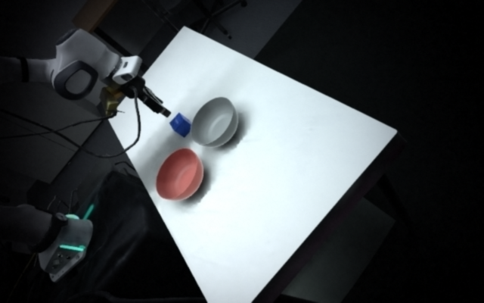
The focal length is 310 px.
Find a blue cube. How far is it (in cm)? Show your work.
Location: (180, 126)
Endpoints: (173, 117), (188, 132)
Size in the image = √((188 − 173)² + (132 − 117)²) = 21 px
True size ≈ 7.6 cm
Distance from the camera = focal length × true size ÷ size in the image = 310 × 7.6 ÷ 21 = 112.2 cm
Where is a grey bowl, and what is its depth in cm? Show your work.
Location: (218, 117)
Endpoints: (195, 142), (233, 104)
Size in the image = √((233 − 195)² + (142 − 104)²) = 54 px
True size ≈ 17.4 cm
Distance from the camera = focal length × true size ÷ size in the image = 310 × 17.4 ÷ 54 = 99.9 cm
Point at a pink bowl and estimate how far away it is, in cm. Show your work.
Location: (182, 169)
Endpoints: (160, 196), (198, 157)
Size in the image = √((198 − 160)² + (196 − 157)²) = 54 px
True size ≈ 17.4 cm
Distance from the camera = focal length × true size ÷ size in the image = 310 × 17.4 ÷ 54 = 99.9 cm
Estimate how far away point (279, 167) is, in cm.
82.8
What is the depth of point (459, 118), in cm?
133.4
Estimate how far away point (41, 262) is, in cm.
101.7
